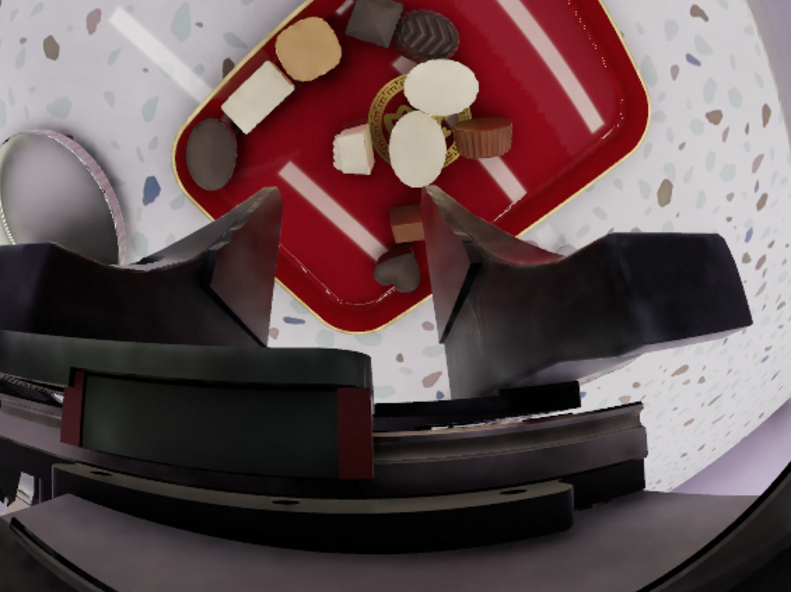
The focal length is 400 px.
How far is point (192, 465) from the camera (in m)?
0.029
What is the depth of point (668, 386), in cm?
32.6
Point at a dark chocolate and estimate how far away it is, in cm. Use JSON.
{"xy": [405, 269], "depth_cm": 23.3}
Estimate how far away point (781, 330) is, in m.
0.301
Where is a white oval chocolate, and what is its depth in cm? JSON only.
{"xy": [457, 86], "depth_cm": 17.6}
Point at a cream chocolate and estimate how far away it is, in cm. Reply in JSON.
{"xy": [255, 105], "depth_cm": 18.6}
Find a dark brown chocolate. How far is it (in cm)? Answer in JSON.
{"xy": [426, 28], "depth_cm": 16.4}
